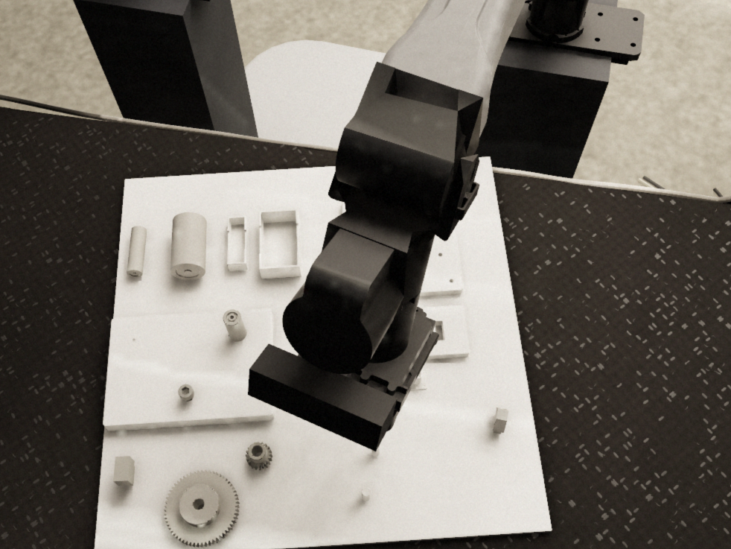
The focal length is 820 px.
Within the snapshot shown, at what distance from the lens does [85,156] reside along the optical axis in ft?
2.888

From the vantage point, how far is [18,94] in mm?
1942

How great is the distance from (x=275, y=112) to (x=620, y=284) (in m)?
0.902

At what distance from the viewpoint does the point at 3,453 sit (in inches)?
28.70

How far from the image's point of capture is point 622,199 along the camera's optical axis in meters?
0.847

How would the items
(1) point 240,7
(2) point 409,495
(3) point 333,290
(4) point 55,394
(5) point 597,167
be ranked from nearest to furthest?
(3) point 333,290, (2) point 409,495, (4) point 55,394, (5) point 597,167, (1) point 240,7

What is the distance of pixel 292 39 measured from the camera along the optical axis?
6.604ft

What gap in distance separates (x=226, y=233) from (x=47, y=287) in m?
0.183

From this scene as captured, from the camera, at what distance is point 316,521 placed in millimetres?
692

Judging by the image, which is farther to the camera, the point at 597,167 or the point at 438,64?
the point at 597,167

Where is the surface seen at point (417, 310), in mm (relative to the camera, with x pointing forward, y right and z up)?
(623, 40, -27)

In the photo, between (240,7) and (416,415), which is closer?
(416,415)

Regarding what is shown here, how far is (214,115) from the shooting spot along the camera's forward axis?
1155mm

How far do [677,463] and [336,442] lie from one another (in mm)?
298

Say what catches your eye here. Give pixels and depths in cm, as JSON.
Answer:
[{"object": "large grey cylinder", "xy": [193, 237], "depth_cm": 78.7}, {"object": "slim grey cylinder", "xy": [133, 264], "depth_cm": 79.2}, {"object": "large grey gear", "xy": [181, 527], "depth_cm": 68.1}]

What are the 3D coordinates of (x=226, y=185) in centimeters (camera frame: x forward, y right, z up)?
(85.3, -14.4, 9.3)

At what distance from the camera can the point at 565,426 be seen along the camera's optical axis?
0.734 meters

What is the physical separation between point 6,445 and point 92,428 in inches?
3.04
